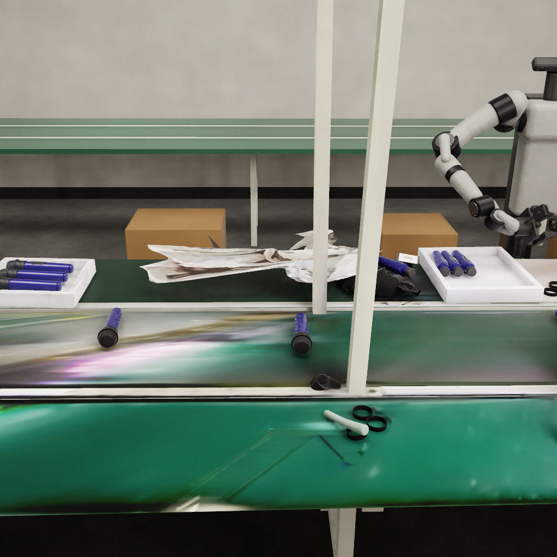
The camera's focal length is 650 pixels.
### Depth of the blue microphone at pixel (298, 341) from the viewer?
Approximately 1.61 m.

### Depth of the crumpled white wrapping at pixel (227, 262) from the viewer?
Approximately 2.00 m.

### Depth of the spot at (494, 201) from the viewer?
Approximately 2.05 m.

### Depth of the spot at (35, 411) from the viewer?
Approximately 1.40 m.

